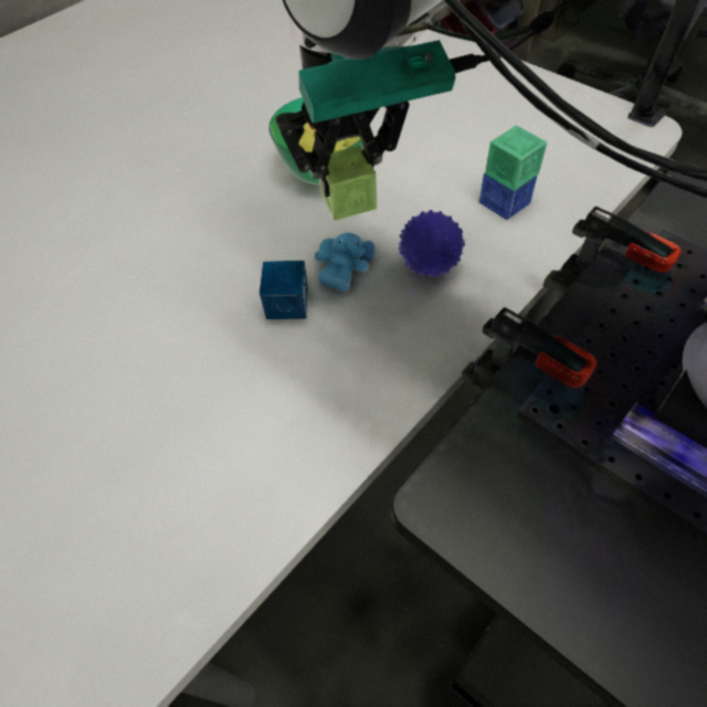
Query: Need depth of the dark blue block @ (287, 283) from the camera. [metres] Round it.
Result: 0.72
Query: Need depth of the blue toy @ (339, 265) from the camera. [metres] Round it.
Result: 0.77
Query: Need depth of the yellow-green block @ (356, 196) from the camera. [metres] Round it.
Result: 0.66
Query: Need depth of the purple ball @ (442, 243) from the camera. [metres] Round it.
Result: 0.72
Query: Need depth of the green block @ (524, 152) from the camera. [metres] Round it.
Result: 0.76
